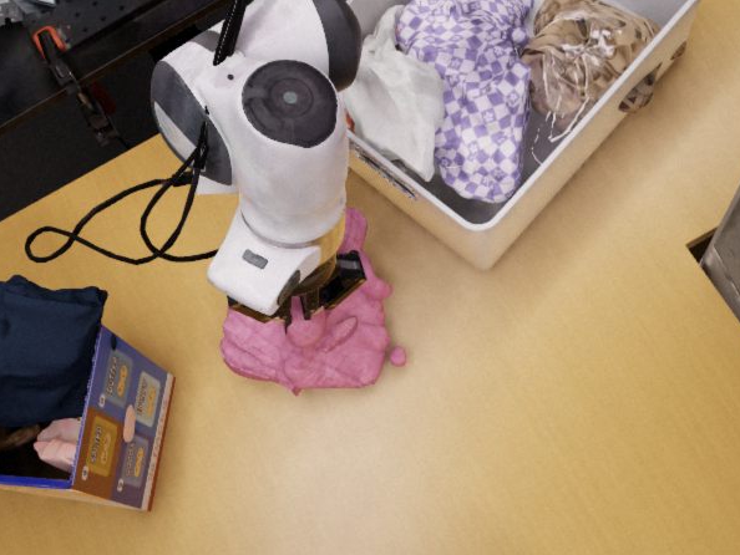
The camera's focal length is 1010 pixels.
Q: For this image, determine the depth of the point at (616, 247). Round it. Answer in a sentence.
A: Along the camera's viewing axis, the point at (616, 247) is 113 cm out.
Q: Camera-to-point at (187, 447) range? Round it. Answer in a sentence.
A: Measured from the camera, the point at (187, 447) is 114 cm away.
Q: How far off is the point at (616, 247) from the point at (65, 3)? Round it. Answer in a sentence.
A: The actual distance between the point at (65, 3) and the point at (616, 247) is close to 72 cm.
Q: farther from camera: the point at (183, 352) or the point at (340, 71)? Answer in a sentence.
A: Comparing how far the point at (183, 352) and the point at (340, 71) are from the camera, the farther is the point at (183, 352).
Q: What's the camera depth reading for the point at (329, 390)? Round it. Answer in a sentence.
A: Relative to the camera, the point at (329, 390) sits at a depth of 113 cm.
